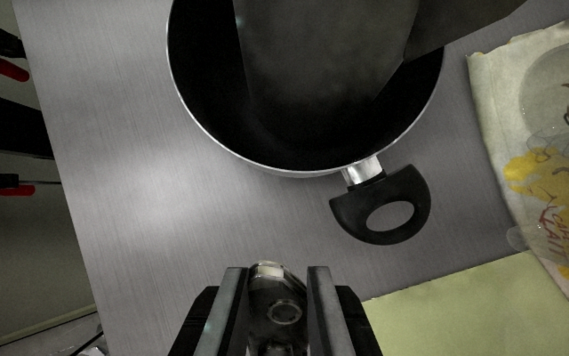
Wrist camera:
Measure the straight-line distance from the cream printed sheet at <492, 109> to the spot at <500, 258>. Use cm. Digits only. 18.4
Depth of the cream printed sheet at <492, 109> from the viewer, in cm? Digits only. 30.5
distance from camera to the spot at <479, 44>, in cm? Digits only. 31.8
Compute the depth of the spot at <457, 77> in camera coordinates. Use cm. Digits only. 31.5
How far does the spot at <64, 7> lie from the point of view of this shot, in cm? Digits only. 32.8
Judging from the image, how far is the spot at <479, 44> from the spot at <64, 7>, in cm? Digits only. 55.1
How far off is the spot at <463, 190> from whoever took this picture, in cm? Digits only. 30.4
